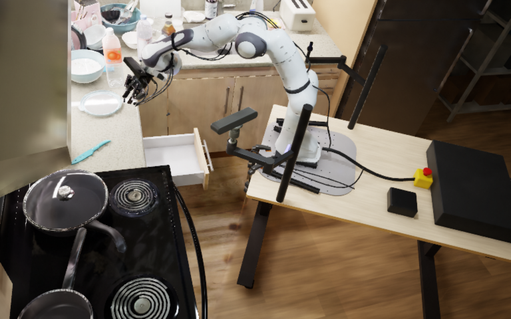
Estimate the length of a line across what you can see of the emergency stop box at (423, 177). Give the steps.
True size ≈ 9.8 cm
Endpoints: (423, 168), (423, 188)
Apparent size = 188 - 168 = 20 px
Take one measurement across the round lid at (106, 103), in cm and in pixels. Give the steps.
True size ≈ 18.8 cm
Endpoints: (80, 103), (121, 103)
Apparent size = 121 - 80 = 41 px
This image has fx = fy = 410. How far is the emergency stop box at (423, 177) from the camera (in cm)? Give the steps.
Depth = focal length * true size / apparent size = 410 * 9.8 / 20 = 200.9 cm
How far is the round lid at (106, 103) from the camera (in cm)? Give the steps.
Depth = focal length * true size / apparent size = 410 * 18.8 / 41 = 188.0 cm
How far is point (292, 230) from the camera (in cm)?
270.6
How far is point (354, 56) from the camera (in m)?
2.540
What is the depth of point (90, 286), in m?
1.325
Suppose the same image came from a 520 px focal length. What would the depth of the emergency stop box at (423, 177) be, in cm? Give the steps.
Depth = focal length * true size / apparent size = 520 * 9.8 / 20 = 254.8 cm
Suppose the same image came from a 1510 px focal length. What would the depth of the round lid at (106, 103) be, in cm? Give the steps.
Depth = focal length * true size / apparent size = 1510 * 18.8 / 41 = 692.4 cm
